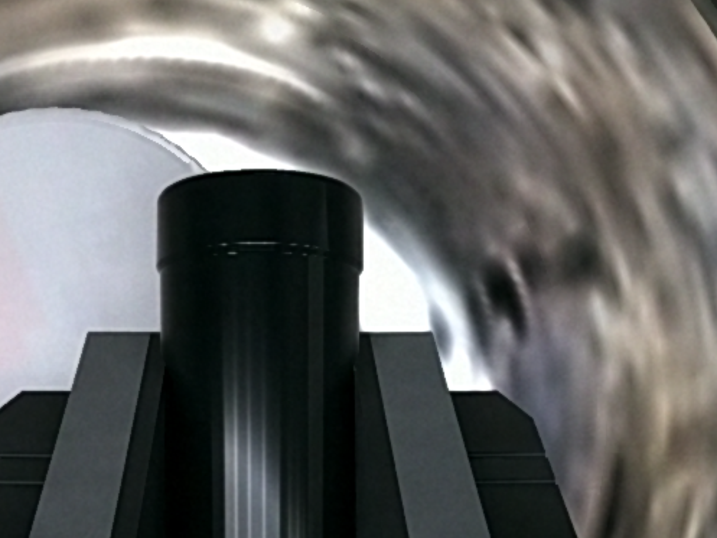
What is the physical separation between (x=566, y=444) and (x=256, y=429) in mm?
58

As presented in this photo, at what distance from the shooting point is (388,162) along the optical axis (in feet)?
0.588

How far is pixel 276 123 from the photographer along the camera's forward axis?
18.0 cm

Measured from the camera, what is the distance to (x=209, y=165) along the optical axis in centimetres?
18.0

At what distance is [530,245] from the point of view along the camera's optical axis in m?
0.174

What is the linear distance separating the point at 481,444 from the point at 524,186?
5.4cm

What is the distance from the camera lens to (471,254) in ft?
0.583

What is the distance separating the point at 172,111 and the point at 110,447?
0.238 feet

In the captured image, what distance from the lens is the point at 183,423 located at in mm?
124

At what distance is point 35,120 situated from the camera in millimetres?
161

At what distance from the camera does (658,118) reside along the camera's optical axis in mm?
155

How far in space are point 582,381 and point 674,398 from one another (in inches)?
0.50

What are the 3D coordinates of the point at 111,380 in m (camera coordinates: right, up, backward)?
(-0.018, -0.008, -0.124)

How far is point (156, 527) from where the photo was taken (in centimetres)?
11.9

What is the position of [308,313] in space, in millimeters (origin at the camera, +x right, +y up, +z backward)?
(-4, -3, -124)

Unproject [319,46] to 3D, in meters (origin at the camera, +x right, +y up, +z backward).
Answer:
(-0.004, 0.023, -0.177)

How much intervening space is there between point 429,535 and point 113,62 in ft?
0.293
